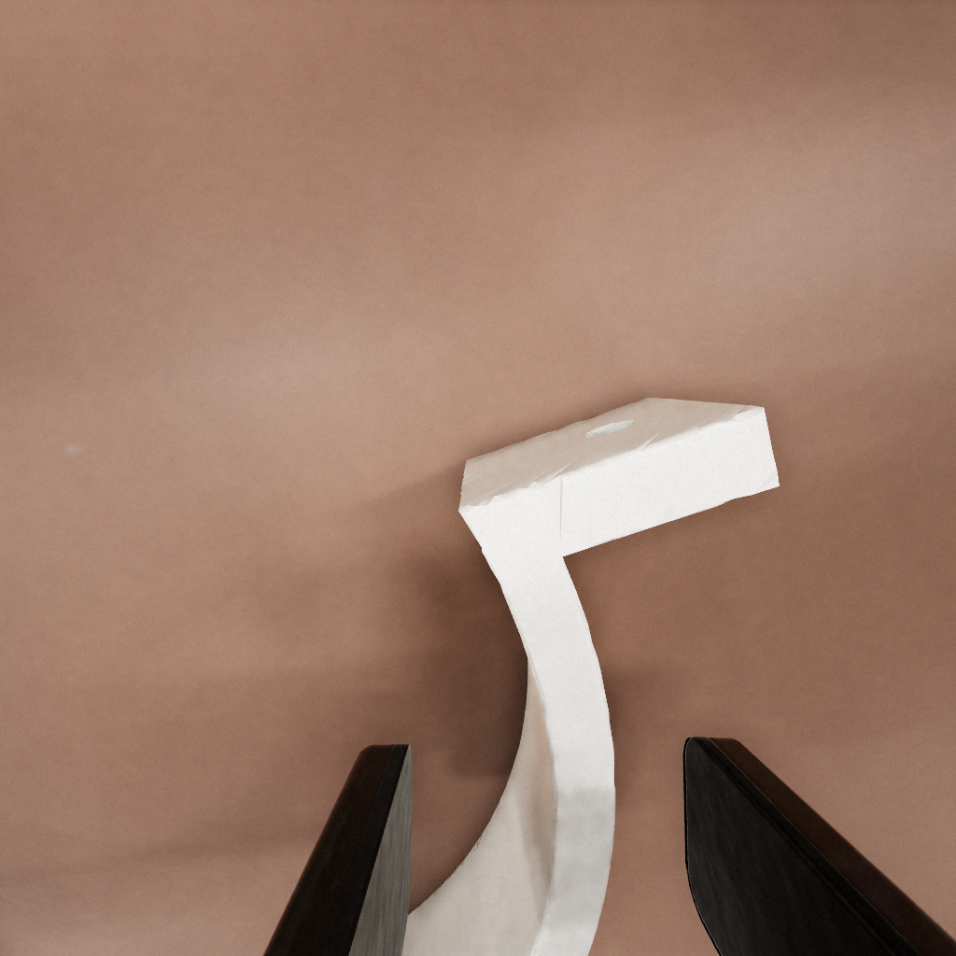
You point straight at the white pipe clamp at column 491, row 903 after moving 0.01 meters left and 0.02 meters down.
Measured sideways from the fingers, the position of the surface at column 212, row 615 is 0.05 meters left.
To aim the arm at the surface at column 191, row 706, jog it 0.06 meters left and 0.01 meters up.
To point right at the surface at column 212, row 615, the image-frame shift for the gripper is up.
In the gripper's forward direction, the gap from the tips to the surface at column 212, row 615 measures 0.01 meters.
The tool-frame vertical offset from the gripper line to the surface at column 451, row 688 comes out to 0.01 meters up.
